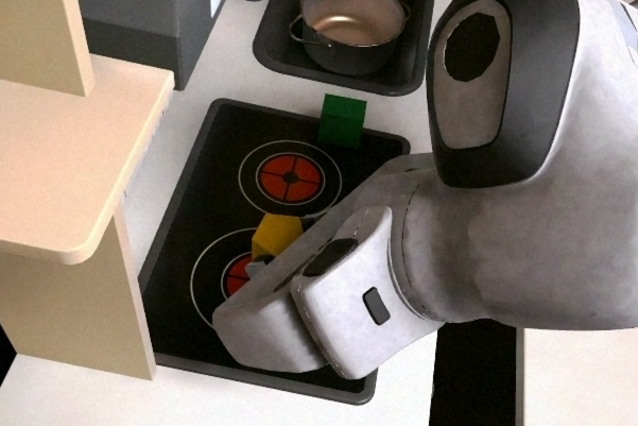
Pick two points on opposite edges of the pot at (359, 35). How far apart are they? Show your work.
Actual size: about 11.7 cm
Opposite edges: (299, 3), (393, 47)
Size in pixels = sqrt((393 - 299)^2 + (47 - 3)^2) = 104 px
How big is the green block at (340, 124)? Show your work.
Actual size: about 4.4 cm
Opposite edges: (337, 145), (346, 97)
Size in pixels = sqrt((346 - 337)^2 + (145 - 97)^2) = 49 px
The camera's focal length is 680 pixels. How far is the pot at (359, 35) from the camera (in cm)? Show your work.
Distance from the camera = focal length * actual size / size in pixels = 680 * 11.7 / 104 = 76.5 cm
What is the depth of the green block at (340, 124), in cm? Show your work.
Distance from the camera = focal length * actual size / size in pixels = 680 * 4.4 / 49 = 61.1 cm
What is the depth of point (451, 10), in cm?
32.8
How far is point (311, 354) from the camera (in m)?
0.379
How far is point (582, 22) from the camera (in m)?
0.298
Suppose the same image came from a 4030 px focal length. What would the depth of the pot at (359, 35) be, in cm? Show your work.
Distance from the camera = focal length * actual size / size in pixels = 4030 * 11.7 / 104 = 453.4 cm
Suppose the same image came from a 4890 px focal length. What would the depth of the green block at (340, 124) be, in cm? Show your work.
Distance from the camera = focal length * actual size / size in pixels = 4890 * 4.4 / 49 = 439.1 cm
